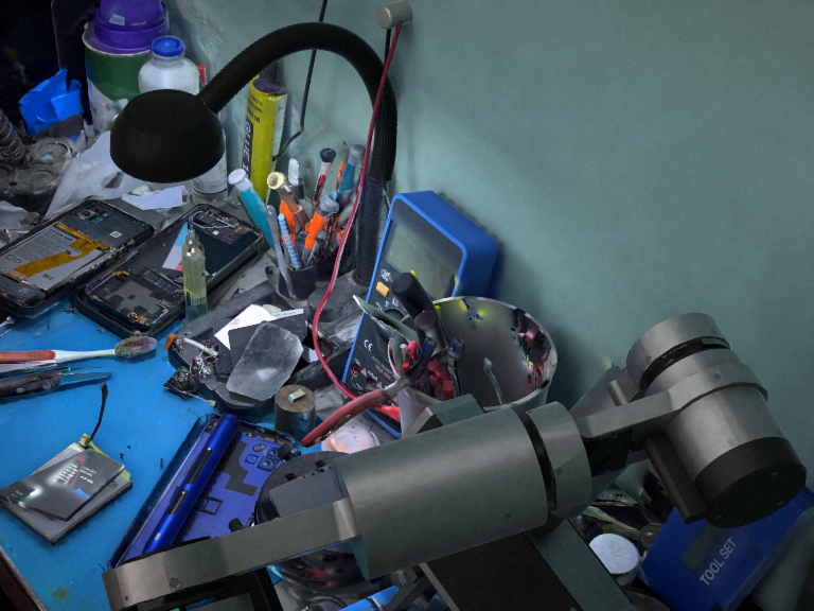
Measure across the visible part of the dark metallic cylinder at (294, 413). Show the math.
Real size ≈ 3.2 cm
Opposite edges: (274, 413), (315, 413)
Apparent size = 315 − 274 = 41 px
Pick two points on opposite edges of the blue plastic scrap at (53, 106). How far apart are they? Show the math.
Real size ≈ 4.3 cm
Opposite edges: (42, 81), (60, 121)
Apparent size = √((60 − 42)² + (121 − 81)²) = 44 px
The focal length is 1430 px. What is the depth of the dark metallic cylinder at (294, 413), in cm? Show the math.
Distance = focal length × real size ÷ apparent size = 1430 × 3.2 ÷ 41 = 111.6 cm
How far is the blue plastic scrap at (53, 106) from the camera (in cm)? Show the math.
Distance = focal length × real size ÷ apparent size = 1430 × 4.3 ÷ 44 = 139.8 cm
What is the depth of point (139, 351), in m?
1.189
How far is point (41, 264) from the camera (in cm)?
125.0
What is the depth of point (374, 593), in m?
1.034
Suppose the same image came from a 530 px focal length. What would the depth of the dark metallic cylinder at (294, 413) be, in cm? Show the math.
Distance = focal length × real size ÷ apparent size = 530 × 3.2 ÷ 41 = 41.4 cm
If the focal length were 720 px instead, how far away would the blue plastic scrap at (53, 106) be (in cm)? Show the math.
Distance = focal length × real size ÷ apparent size = 720 × 4.3 ÷ 44 = 70.4 cm
